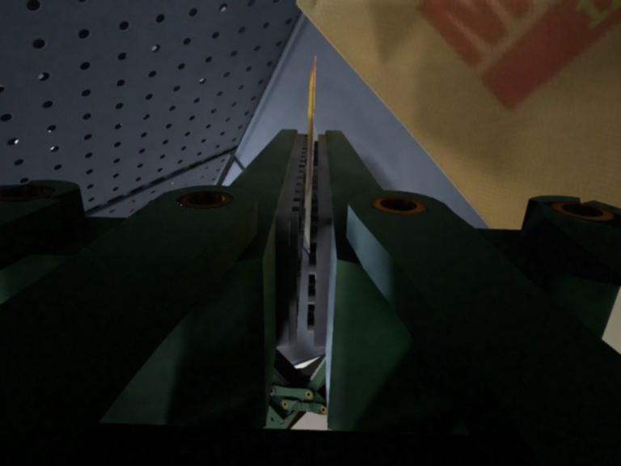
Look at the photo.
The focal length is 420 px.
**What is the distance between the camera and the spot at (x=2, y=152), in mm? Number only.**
278

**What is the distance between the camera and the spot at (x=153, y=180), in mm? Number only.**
460

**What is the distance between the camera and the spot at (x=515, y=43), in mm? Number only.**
136

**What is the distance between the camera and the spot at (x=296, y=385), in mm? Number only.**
448

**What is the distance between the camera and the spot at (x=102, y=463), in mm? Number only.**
22

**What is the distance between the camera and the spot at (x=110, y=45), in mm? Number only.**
264

